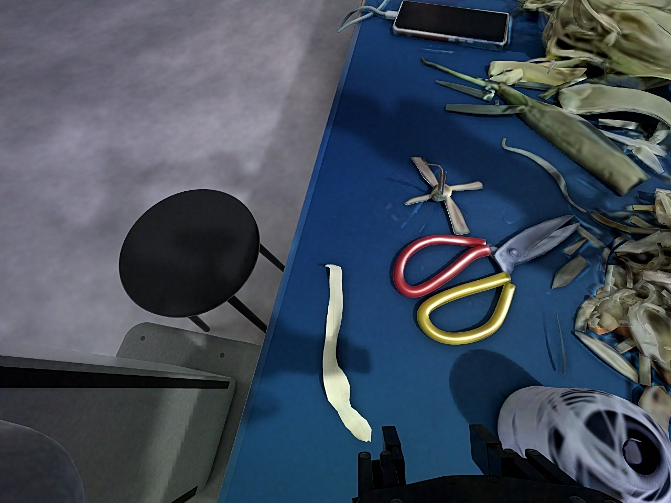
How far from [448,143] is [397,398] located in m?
0.311

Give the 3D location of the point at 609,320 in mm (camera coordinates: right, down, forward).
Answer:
(255, 65, 289)

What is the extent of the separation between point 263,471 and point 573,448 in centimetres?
22.8

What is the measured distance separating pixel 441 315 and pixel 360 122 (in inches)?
10.73

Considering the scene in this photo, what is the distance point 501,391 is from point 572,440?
94 mm

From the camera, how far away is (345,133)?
41.4cm

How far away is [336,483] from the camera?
0.259 metres

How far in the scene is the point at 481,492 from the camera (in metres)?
0.109

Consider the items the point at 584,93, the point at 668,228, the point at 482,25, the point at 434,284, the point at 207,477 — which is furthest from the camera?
the point at 207,477

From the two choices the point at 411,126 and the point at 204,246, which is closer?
the point at 411,126

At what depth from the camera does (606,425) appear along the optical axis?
184mm

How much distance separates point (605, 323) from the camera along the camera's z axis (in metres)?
0.289

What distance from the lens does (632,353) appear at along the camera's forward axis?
0.950ft

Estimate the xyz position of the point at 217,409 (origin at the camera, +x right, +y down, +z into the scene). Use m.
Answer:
(-0.246, 0.331, 0.651)

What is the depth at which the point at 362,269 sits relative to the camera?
33.5 cm

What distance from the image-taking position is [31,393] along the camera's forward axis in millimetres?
262

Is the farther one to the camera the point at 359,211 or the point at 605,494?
the point at 359,211
